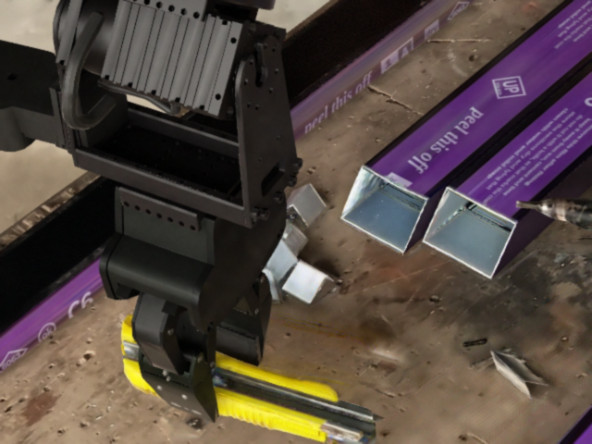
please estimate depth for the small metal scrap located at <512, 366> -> 91.7 cm.
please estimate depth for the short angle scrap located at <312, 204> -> 103.1 cm.
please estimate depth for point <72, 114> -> 72.5 cm.
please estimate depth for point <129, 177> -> 77.3 cm.
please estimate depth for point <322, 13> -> 113.8 cm.
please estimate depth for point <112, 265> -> 79.1 cm.
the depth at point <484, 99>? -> 106.2 cm.
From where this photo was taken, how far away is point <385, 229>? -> 101.9 cm.
